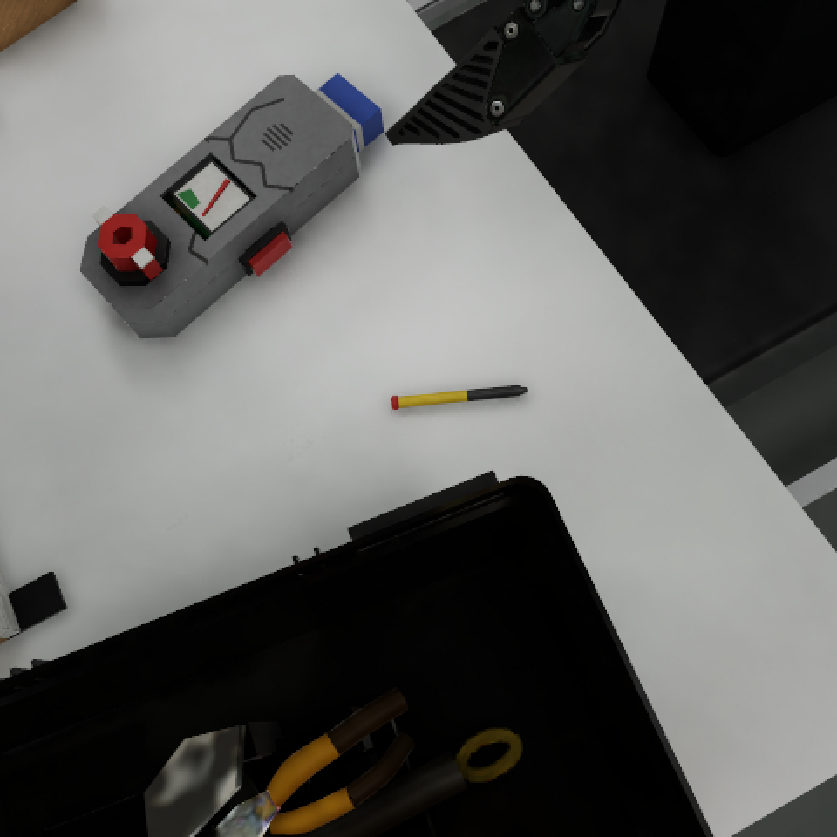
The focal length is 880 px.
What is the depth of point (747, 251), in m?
0.965
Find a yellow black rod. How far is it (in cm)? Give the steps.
Pixel: (471, 393)
Endpoints: (390, 403), (528, 390)
Apparent size = √((528 - 390)² + (403 - 390)²) = 139 px
Physical size ≈ 8.2 cm
Distance = focal length × physical size / apparent size = 880 × 8.2 / 139 = 51.9 cm
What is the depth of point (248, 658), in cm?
49.9
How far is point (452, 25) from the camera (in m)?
1.123
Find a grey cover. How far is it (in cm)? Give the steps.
Pixel: (281, 133)
Endpoints: (103, 298), (328, 104)
Apparent size = √((328 - 103)² + (298 - 104)²) = 297 px
Physical size ≈ 19.0 cm
Distance = focal length × physical size / apparent size = 880 × 19.0 / 297 = 56.3 cm
